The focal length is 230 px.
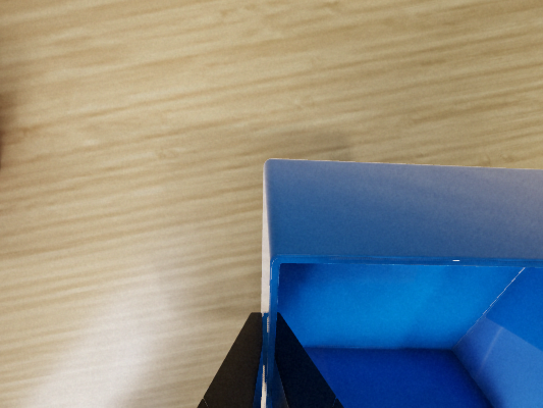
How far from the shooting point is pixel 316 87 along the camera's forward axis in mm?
140

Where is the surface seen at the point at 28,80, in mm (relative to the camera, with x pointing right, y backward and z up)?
(-141, -124, 71)

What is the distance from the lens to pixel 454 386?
4.71 inches

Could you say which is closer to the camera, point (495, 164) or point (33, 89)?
point (33, 89)

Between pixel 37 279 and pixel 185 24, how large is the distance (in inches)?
7.16

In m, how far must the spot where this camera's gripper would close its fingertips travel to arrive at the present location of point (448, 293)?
0.086

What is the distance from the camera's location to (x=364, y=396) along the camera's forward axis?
11.1 cm

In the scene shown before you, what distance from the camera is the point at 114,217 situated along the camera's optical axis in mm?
138

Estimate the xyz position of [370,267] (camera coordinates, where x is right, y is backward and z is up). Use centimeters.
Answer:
(4.0, -9.8, -2.6)

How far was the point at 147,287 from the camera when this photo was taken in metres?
0.146

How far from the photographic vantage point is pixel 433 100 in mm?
148

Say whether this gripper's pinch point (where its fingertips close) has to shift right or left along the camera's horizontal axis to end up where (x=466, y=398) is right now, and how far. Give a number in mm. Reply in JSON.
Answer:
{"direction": "right", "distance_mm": 94}

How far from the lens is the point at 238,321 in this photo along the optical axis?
15.5 cm

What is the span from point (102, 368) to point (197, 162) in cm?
15.5

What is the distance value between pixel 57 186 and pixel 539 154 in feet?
0.991

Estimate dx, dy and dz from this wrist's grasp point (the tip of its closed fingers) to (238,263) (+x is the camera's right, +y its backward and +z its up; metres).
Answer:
(-0.019, -0.066, 0.005)

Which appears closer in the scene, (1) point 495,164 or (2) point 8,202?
(2) point 8,202

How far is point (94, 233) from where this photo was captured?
13.8cm

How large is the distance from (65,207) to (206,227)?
0.286 ft

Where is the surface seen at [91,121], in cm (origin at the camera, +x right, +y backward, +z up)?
(-10.8, -13.0, 4.9)

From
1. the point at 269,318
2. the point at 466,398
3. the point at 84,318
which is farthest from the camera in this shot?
the point at 84,318

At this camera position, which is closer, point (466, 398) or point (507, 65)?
point (466, 398)

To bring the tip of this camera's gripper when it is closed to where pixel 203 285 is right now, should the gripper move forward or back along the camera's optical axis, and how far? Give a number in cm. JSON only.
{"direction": "forward", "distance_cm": 6.6}

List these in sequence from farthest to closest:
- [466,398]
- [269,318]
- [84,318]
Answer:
1. [84,318]
2. [466,398]
3. [269,318]

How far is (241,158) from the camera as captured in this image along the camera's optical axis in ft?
0.464

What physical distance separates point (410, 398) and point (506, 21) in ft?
0.701

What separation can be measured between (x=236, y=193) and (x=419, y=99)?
0.125 m
